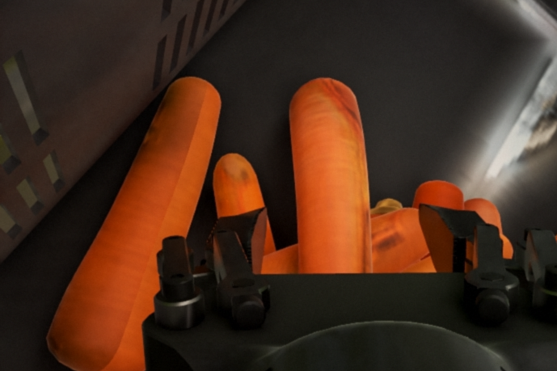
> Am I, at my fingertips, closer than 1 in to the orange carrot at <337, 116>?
no
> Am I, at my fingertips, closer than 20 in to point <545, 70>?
yes
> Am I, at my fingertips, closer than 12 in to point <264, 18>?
yes
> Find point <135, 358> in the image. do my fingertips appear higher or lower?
higher
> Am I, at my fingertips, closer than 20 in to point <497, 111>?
yes
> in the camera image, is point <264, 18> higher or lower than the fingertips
higher
